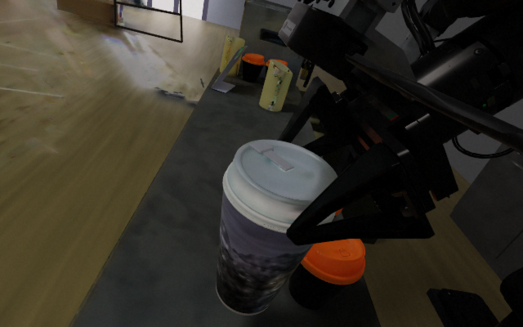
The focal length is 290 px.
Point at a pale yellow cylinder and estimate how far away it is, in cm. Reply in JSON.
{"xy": [273, 96], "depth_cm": 91.5}
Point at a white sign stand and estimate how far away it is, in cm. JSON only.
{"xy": [221, 86], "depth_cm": 102.2}
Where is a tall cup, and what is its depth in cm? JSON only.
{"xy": [239, 273], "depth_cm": 22.9}
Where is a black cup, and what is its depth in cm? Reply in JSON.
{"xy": [306, 294], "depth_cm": 35.4}
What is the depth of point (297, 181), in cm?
20.3
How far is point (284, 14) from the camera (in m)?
1.137
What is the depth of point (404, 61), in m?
0.157
